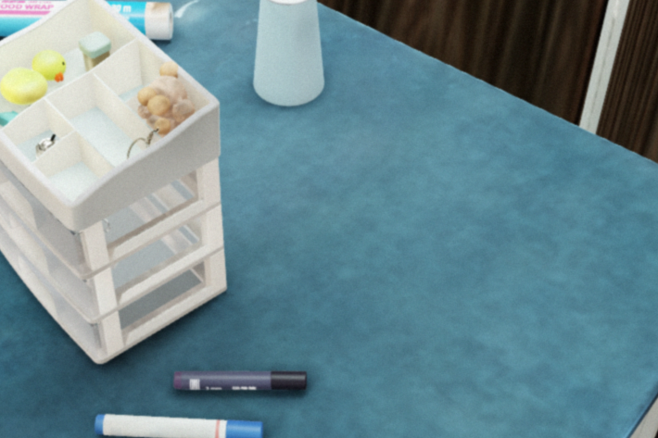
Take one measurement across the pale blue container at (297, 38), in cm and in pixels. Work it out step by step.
Actual size ≈ 7.2 cm
Edge pixels: (257, 36), (320, 41)
Size in pixels = √((320 − 257)² + (41 − 36)²) = 63 px
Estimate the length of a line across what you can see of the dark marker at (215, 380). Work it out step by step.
Actual size ≈ 8.7 cm
Edge pixels: (173, 380), (270, 380)
Size in pixels = 270 − 173 = 97 px
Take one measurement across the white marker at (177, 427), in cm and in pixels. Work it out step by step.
Actual size ≈ 11.5 cm
Edge pixels: (94, 424), (225, 430)
Size in pixels = √((225 − 94)² + (430 − 424)²) = 131 px
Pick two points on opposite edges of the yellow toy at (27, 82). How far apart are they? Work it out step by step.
Actual size ≈ 6.6 cm
Edge pixels: (4, 97), (64, 59)
Size in pixels = √((64 − 4)² + (97 − 59)²) = 71 px
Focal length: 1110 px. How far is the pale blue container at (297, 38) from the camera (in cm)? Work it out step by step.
Distance from the camera = focal length × actual size ÷ size in pixels = 1110 × 7.2 ÷ 63 = 126.9 cm
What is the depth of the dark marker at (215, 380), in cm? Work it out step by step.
Distance from the camera = focal length × actual size ÷ size in pixels = 1110 × 8.7 ÷ 97 = 99.6 cm
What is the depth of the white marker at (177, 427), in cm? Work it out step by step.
Distance from the camera = focal length × actual size ÷ size in pixels = 1110 × 11.5 ÷ 131 = 97.4 cm
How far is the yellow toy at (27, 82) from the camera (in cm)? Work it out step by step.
Distance from the camera = focal length × actual size ÷ size in pixels = 1110 × 6.6 ÷ 71 = 103.2 cm
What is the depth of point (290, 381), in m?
1.005
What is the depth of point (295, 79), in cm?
126.9
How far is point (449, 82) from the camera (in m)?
1.323
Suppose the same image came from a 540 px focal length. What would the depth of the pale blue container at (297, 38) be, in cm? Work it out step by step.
Distance from the camera = focal length × actual size ÷ size in pixels = 540 × 7.2 ÷ 63 = 61.7 cm
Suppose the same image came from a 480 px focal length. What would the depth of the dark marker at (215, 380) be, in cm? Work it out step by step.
Distance from the camera = focal length × actual size ÷ size in pixels = 480 × 8.7 ÷ 97 = 43.1 cm
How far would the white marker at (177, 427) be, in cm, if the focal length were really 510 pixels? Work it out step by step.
Distance from the camera = focal length × actual size ÷ size in pixels = 510 × 11.5 ÷ 131 = 44.8 cm
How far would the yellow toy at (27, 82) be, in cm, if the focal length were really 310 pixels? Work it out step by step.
Distance from the camera = focal length × actual size ÷ size in pixels = 310 × 6.6 ÷ 71 = 28.8 cm
